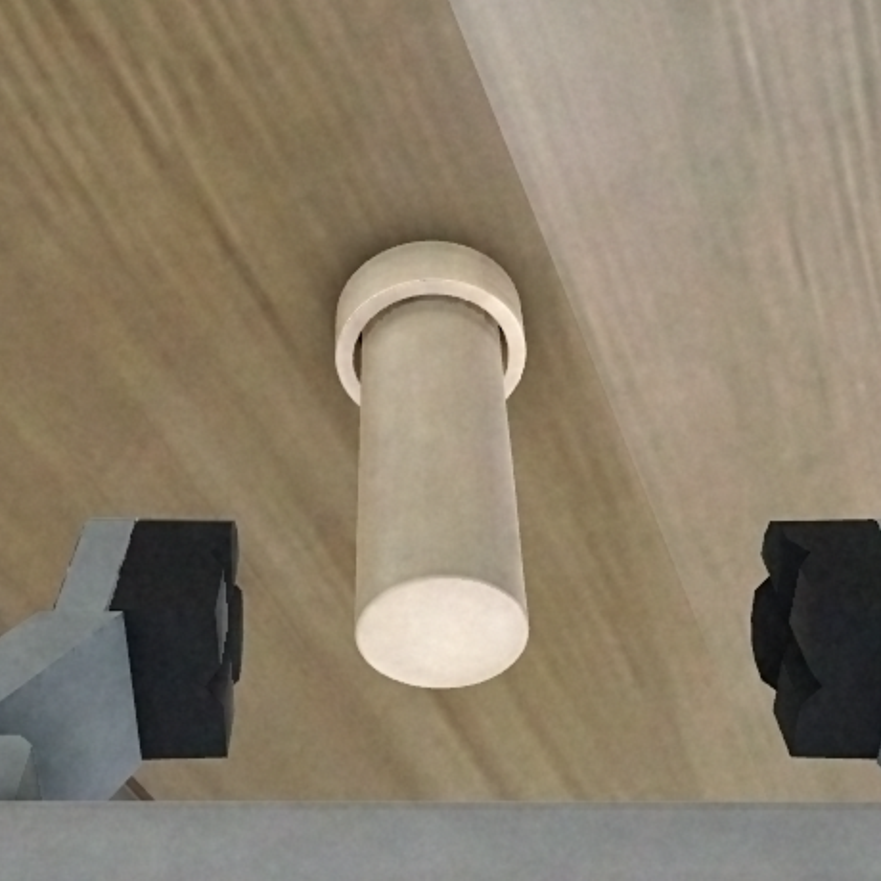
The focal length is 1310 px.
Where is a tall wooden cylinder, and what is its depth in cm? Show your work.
Position in the image: (408, 608)
Edges: (358, 491), (514, 491)
Size in pixels = 514 - 358 = 156 px
Real size ≈ 2.8 cm
Distance = focal length · real size / size in pixels = 1310 · 2.8 / 156 = 23.5 cm
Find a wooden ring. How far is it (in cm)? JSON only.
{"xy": [397, 263], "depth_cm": 26.9}
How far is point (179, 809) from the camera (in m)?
0.08
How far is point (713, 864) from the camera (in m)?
0.08
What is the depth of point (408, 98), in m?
0.25
